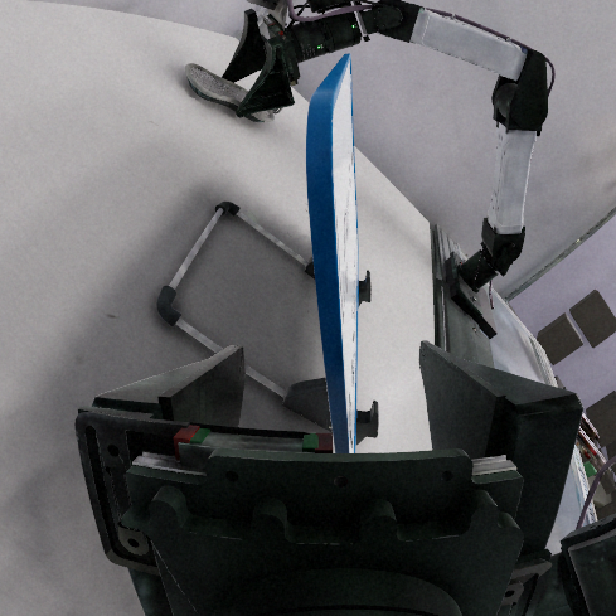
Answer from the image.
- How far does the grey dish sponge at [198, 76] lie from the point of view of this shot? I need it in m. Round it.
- 0.44 m
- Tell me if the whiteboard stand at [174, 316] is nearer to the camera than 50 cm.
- yes
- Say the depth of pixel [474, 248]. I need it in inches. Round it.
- 39 in
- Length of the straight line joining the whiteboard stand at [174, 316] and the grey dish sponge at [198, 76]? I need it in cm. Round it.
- 39 cm
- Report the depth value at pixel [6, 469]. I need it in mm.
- 119 mm
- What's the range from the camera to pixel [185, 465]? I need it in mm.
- 73 mm
